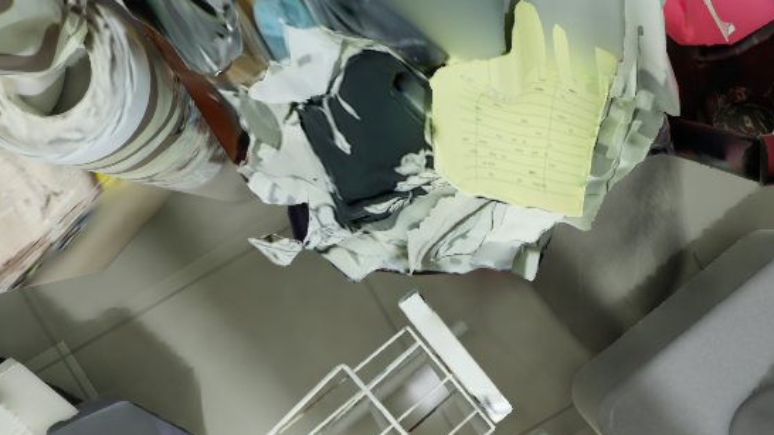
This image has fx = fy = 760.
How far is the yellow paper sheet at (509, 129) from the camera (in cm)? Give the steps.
Physical size: about 16.8 cm
Edges: (493, 201), (537, 14)
Size in the image = sqrt((537 - 493)^2 + (201 - 14)^2) = 192 px
Distance from the camera = focal length * physical size / size in the image = 760 * 16.8 / 192 = 66.5 cm
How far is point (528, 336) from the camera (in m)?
1.532
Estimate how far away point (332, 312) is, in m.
1.518
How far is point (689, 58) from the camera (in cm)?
78.0
